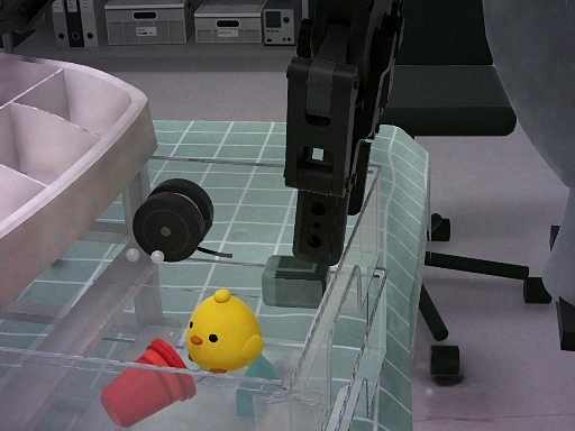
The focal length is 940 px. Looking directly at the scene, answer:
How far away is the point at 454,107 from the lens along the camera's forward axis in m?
1.863

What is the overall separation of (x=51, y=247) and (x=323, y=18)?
0.150 m

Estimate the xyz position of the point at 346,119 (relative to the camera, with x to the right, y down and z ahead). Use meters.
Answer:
(0.022, -0.036, 0.354)

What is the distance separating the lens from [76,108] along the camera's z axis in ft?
1.719

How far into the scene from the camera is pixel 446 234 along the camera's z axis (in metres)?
2.376

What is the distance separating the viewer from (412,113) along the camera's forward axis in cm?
185.8

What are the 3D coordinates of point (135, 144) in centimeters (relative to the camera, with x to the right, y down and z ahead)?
(-7.9, -3.7, 48.8)

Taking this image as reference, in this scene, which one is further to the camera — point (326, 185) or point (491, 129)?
point (491, 129)

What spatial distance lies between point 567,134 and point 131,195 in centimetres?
40.4

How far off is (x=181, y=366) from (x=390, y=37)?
15.8 centimetres

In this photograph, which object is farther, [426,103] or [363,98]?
[426,103]

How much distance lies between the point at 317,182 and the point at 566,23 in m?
0.240

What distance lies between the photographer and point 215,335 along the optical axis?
1.323ft

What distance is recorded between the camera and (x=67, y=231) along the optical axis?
16.31 inches

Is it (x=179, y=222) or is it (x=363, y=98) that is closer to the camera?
(x=363, y=98)

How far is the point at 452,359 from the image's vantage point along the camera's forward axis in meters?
1.848

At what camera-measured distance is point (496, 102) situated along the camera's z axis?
6.170 feet
